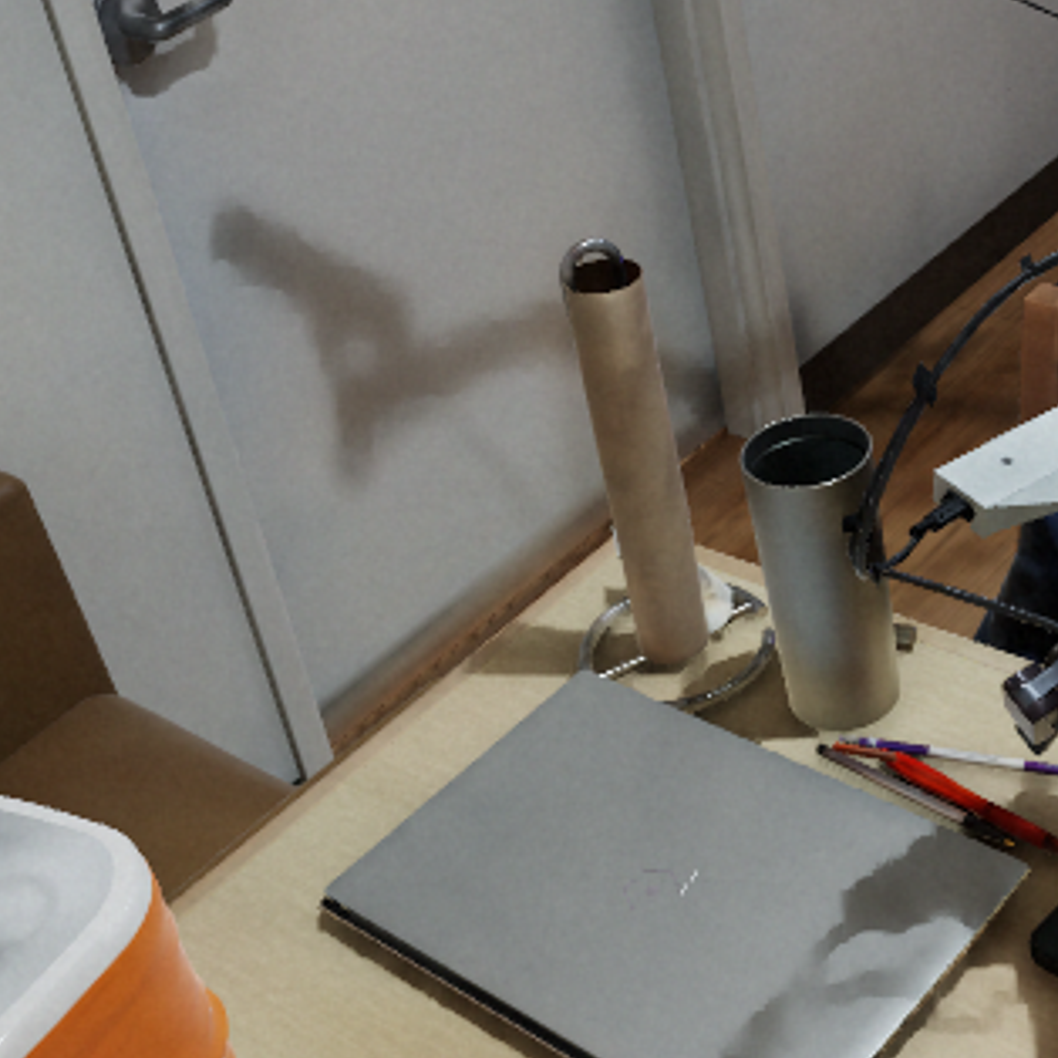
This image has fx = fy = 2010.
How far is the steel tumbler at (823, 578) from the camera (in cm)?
126.6
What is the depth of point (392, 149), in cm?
237.8
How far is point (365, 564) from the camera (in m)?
2.48
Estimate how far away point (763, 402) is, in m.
2.95
